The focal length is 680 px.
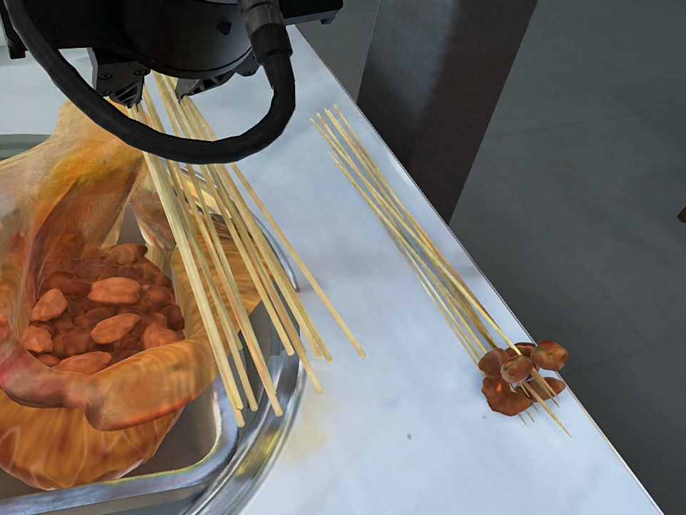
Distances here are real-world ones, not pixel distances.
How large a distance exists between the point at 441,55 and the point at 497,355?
11.37 inches

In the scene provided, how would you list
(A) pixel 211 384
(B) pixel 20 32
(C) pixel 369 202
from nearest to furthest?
(B) pixel 20 32, (A) pixel 211 384, (C) pixel 369 202

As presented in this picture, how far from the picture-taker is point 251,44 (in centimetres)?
20.5

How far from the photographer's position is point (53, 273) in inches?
19.98

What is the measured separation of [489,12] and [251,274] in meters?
0.406

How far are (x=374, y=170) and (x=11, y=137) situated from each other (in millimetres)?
304

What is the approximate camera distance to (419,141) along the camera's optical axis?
2.236ft

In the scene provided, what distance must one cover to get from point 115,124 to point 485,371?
33.3 cm

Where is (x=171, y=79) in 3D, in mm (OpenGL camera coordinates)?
(-98, 102, -387)

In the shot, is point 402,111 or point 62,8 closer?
point 62,8

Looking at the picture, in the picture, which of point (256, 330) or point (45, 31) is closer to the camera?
point (45, 31)

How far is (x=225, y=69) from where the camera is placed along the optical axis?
282 mm

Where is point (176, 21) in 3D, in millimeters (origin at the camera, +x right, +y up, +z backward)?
(-58, 82, -237)

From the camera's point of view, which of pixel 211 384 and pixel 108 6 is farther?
pixel 211 384

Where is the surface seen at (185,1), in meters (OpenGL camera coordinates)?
(-0.052, 0.084, -0.222)

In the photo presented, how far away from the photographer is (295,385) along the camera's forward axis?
17.40 inches

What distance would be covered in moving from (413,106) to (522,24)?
4.78 inches

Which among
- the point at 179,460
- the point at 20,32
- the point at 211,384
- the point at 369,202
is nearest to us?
the point at 20,32

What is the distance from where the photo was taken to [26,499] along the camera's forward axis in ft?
1.207

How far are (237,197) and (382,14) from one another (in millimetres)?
412

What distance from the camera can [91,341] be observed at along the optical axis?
465 mm

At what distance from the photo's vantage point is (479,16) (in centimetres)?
59.7

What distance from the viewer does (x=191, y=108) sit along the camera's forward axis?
1.245ft
